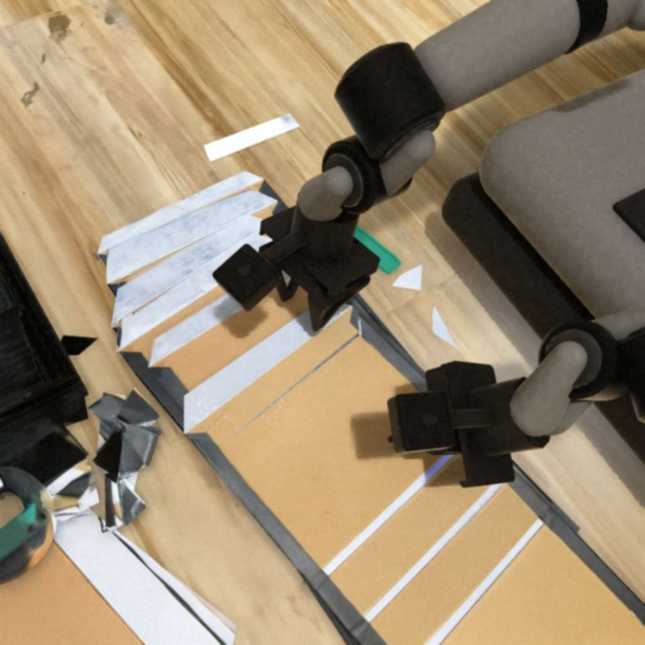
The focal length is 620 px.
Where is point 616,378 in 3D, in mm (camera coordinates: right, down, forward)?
(205, 39, 434)

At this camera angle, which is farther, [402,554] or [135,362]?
[135,362]

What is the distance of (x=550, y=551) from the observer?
0.595m

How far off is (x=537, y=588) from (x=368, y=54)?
48.7 cm

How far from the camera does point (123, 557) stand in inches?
21.68

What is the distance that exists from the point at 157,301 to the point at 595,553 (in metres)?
0.508

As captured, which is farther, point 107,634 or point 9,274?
point 9,274

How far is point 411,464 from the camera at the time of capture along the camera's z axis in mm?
613

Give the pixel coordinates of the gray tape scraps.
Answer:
(45, 458)

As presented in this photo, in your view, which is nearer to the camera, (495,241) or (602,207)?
(602,207)

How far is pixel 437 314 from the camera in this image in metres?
0.718

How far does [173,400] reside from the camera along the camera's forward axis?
24.23 inches

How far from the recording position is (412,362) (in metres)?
0.670

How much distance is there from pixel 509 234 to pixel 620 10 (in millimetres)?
229

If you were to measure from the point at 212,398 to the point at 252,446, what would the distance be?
63 mm

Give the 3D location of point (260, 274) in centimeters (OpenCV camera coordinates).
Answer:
(-5.1, -4.0, 51.3)

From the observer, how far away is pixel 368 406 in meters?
0.636

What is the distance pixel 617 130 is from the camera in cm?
60.4
